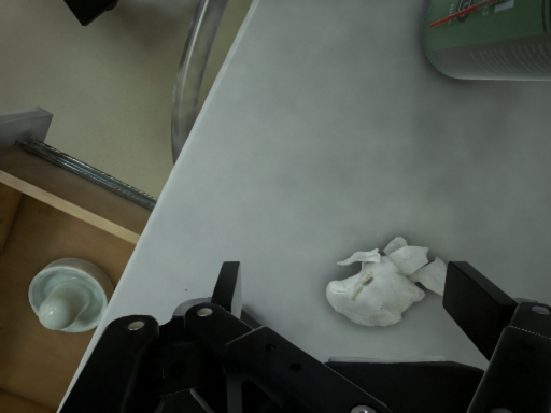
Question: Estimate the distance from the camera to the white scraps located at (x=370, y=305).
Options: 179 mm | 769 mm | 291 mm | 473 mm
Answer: 291 mm

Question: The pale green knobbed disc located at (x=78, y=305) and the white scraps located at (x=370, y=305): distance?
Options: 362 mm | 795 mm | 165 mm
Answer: 362 mm

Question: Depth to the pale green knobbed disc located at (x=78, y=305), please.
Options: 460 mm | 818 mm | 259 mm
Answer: 460 mm

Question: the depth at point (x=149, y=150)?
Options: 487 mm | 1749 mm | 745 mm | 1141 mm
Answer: 1141 mm

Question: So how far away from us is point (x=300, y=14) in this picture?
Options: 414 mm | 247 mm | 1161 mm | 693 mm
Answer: 247 mm

